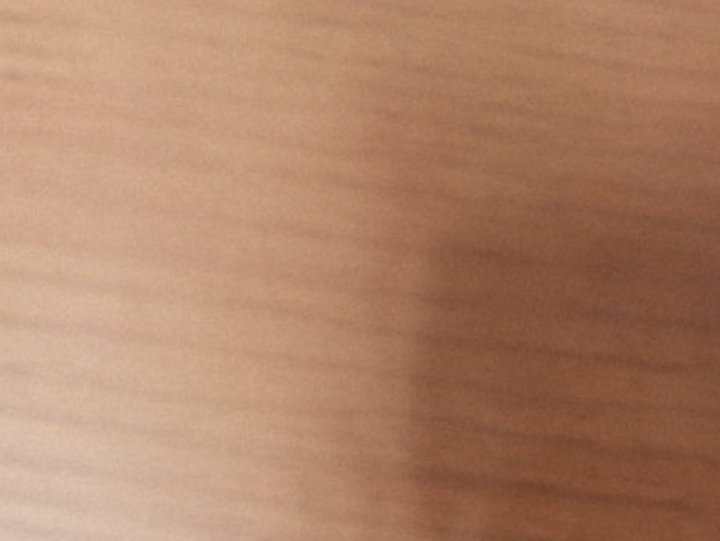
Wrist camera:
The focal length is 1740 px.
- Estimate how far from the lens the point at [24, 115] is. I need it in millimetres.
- Around 208 mm.
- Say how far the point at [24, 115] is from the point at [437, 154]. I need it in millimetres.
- That's roughly 50 mm.
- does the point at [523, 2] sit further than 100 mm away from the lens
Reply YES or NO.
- YES
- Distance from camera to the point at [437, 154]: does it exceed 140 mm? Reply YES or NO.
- YES
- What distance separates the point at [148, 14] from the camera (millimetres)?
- It's about 209 mm away.
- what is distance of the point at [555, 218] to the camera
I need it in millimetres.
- Around 207 mm.
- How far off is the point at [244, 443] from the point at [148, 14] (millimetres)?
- My estimate is 53 mm.
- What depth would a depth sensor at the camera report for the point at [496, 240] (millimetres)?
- Depth: 207 mm.
